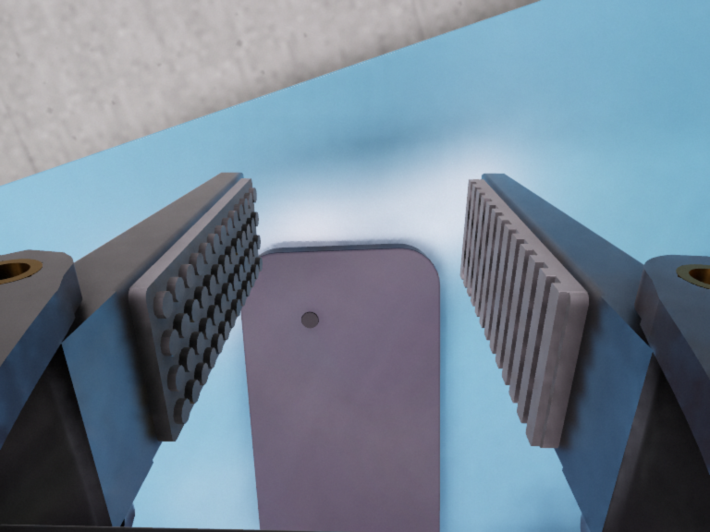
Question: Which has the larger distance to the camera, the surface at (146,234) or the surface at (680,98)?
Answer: the surface at (680,98)

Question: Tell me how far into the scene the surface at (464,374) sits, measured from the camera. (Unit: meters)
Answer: 0.222 metres

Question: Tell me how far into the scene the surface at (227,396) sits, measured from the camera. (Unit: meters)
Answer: 0.223 metres

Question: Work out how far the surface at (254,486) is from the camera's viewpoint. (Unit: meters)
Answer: 0.233 metres

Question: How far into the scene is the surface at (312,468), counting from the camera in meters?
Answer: 0.217 metres

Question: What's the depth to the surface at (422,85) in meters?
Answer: 0.196 metres

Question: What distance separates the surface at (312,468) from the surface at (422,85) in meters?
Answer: 0.169 metres

